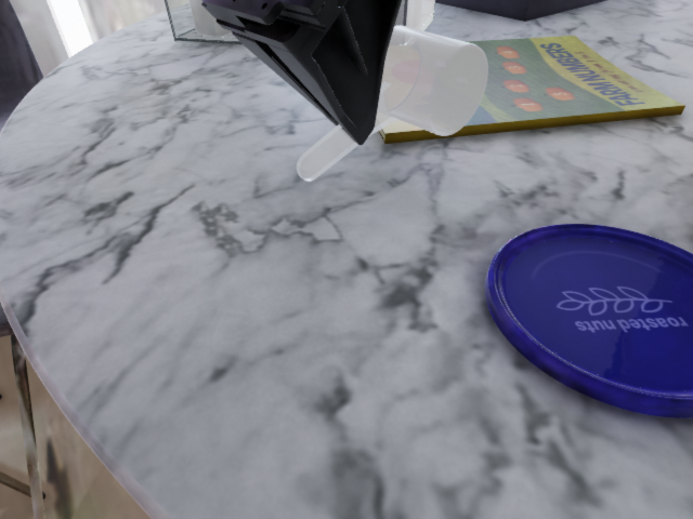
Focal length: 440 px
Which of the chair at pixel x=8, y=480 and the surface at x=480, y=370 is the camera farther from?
chair at pixel x=8, y=480
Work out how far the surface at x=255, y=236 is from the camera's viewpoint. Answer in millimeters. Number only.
201
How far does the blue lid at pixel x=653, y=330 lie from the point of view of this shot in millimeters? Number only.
153
